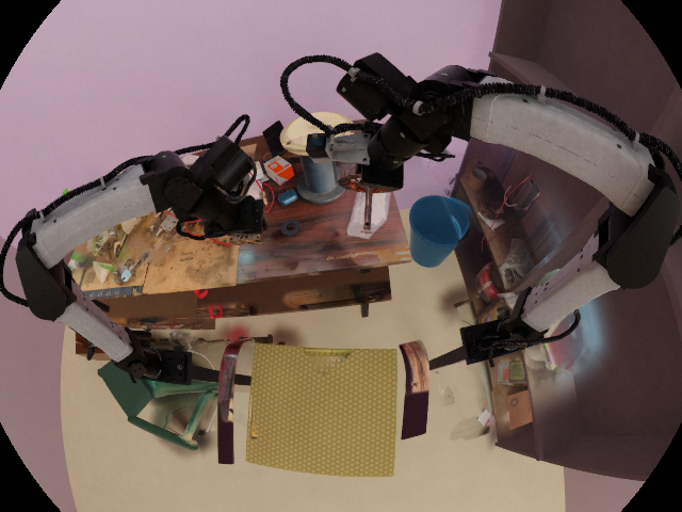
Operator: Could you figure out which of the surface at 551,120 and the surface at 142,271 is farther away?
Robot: The surface at 142,271.
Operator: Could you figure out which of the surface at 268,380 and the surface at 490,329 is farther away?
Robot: The surface at 268,380.
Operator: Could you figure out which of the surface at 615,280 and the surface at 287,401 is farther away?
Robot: The surface at 287,401.
